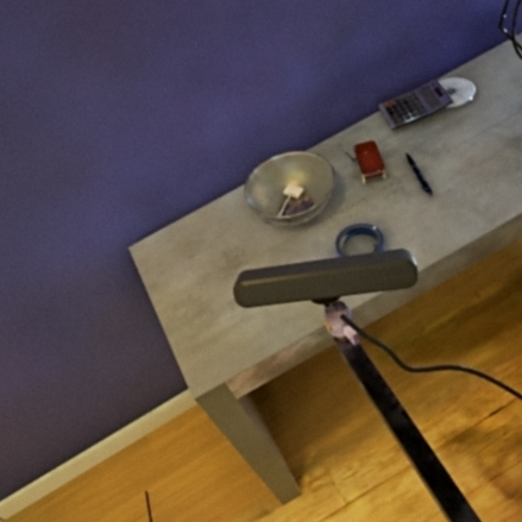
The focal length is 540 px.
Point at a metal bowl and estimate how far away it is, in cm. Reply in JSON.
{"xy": [288, 164], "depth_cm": 123.1}
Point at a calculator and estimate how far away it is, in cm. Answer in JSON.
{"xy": [402, 105], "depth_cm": 129.2}
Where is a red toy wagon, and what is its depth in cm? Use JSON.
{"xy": [364, 157], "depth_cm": 120.8}
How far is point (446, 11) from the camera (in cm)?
124.9
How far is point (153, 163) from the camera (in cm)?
117.2
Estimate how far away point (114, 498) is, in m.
1.72
